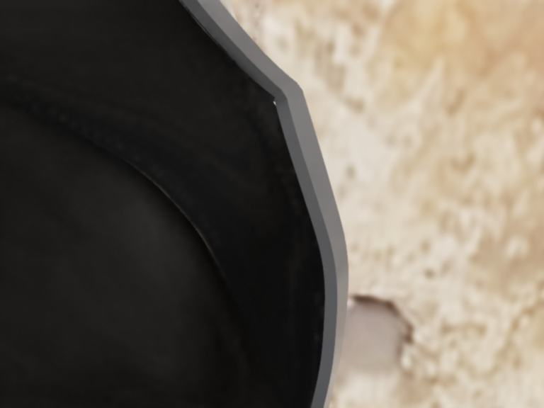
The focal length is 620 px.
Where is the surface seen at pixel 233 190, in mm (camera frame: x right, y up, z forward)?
(-6, 2, 92)

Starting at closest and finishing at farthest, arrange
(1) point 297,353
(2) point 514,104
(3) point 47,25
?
(3) point 47,25, (1) point 297,353, (2) point 514,104

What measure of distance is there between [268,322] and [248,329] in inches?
0.53

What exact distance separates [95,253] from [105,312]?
0.016 metres

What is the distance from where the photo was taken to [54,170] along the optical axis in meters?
0.118

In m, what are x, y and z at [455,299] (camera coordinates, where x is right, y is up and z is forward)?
(0.044, -0.023, 0.148)

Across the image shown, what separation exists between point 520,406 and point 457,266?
40mm

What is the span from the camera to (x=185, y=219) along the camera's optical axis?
0.127 m

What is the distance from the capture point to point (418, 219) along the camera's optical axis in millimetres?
145

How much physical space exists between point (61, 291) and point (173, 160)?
55 millimetres

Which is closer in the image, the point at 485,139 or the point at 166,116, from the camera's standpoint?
the point at 166,116

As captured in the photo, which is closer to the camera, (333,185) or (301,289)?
(301,289)

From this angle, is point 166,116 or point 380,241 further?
point 380,241

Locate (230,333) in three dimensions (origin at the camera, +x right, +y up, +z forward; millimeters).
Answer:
(-9, -29, 138)

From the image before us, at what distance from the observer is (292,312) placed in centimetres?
11.0

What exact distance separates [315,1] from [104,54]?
65 millimetres

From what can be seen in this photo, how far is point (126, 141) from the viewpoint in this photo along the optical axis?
3.99 inches

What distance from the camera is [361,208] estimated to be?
145 mm

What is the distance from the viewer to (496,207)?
5.64 inches

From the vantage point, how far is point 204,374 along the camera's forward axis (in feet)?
0.464

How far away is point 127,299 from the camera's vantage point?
0.134 metres

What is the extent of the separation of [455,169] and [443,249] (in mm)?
19

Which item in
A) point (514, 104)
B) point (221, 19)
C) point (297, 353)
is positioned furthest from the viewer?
point (514, 104)
